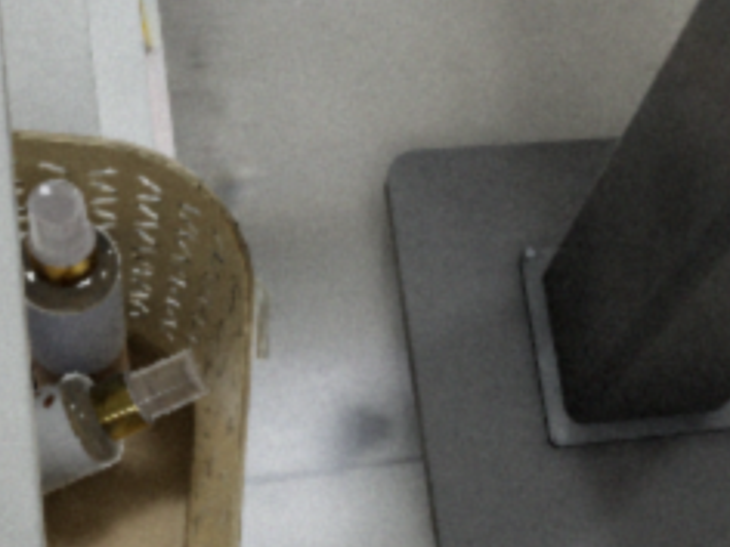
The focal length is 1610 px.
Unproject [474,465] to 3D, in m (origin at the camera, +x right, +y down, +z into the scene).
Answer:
(0.099, 0.173, 1.447)

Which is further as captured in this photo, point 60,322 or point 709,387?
point 709,387

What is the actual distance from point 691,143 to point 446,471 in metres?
0.480

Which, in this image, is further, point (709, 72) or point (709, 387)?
point (709, 387)

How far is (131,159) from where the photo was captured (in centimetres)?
62.8

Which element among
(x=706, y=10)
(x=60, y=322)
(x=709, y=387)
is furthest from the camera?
(x=709, y=387)

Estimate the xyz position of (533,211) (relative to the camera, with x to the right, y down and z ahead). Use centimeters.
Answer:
(16.1, -5.9, 154.3)

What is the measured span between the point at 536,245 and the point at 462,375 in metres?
0.151

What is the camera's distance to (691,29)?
105.5cm

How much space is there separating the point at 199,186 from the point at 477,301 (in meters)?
0.904

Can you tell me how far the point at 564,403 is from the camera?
4.787ft

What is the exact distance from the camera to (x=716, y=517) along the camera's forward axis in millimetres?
1451

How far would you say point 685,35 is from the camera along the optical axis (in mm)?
1067

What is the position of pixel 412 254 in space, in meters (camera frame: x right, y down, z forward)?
(0.045, -0.017, 1.514)

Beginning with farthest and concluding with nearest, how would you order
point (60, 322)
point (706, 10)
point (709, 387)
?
point (709, 387) → point (706, 10) → point (60, 322)

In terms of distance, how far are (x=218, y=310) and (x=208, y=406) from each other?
0.185 ft

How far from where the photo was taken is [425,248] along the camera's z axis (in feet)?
4.980

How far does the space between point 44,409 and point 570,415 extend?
0.834 m

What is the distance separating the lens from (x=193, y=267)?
2.217 feet

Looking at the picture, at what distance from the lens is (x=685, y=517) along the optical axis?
1.448 meters

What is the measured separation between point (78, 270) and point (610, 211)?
0.697 m

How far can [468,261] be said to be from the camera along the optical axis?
151.8 cm
